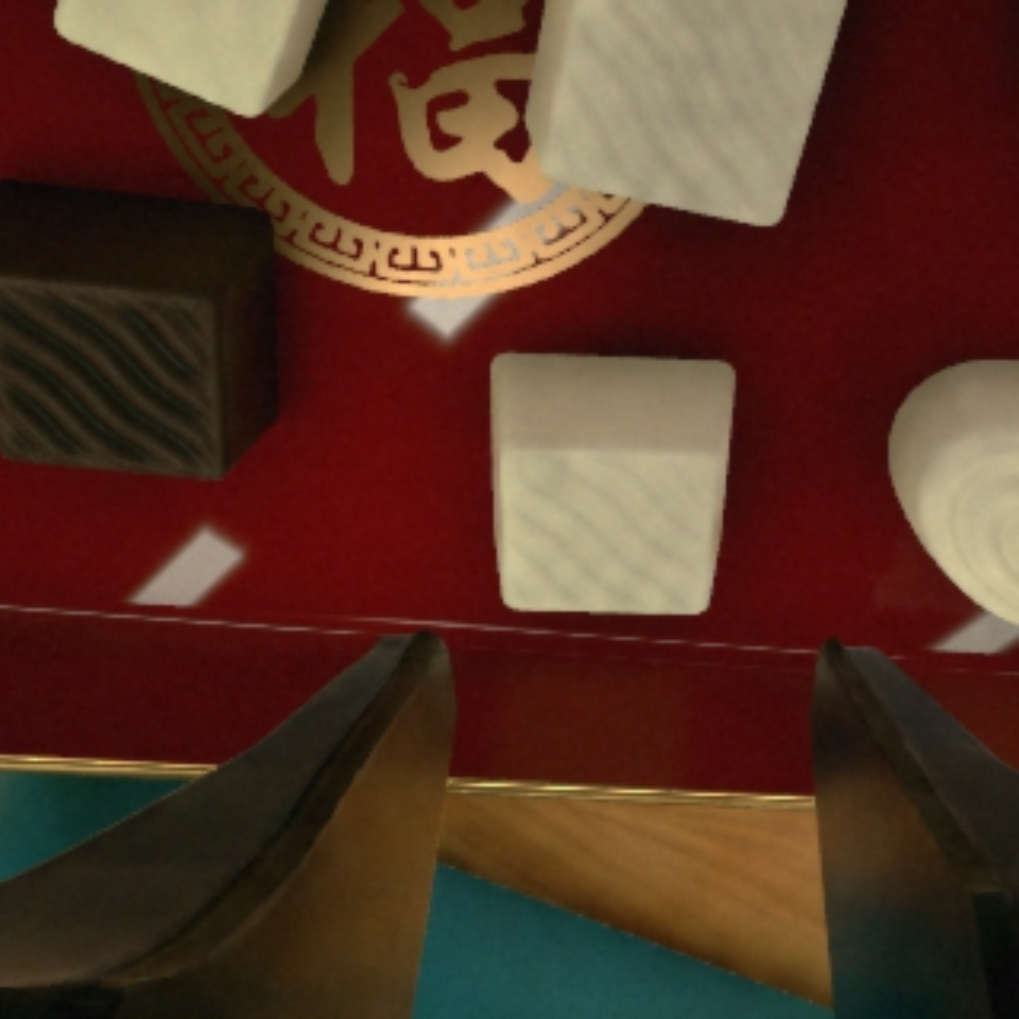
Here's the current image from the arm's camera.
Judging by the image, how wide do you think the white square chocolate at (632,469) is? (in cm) Something like 2.4 cm.
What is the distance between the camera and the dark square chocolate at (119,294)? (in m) About 0.145 m.
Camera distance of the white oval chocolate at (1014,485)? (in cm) 16.6 cm.
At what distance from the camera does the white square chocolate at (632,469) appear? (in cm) Looks like 15.9 cm.
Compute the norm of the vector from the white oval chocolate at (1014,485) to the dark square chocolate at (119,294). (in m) Estimated: 0.094 m.
